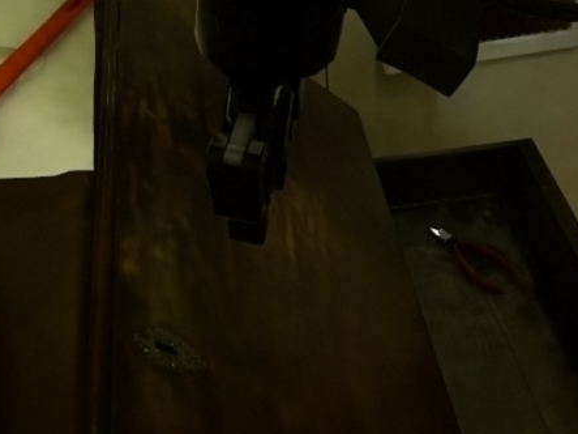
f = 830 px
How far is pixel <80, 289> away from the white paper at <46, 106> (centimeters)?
about 19.1 cm
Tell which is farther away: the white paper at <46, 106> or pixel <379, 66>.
pixel <379, 66>
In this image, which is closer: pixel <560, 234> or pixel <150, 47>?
pixel <150, 47>
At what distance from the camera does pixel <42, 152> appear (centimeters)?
about 58.5 cm
